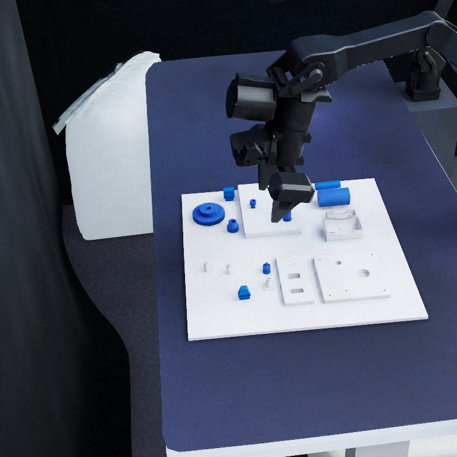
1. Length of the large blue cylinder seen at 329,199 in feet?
0.2 ft
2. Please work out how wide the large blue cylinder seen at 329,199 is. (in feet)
0.1 ft
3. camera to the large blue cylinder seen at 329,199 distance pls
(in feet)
4.6 ft
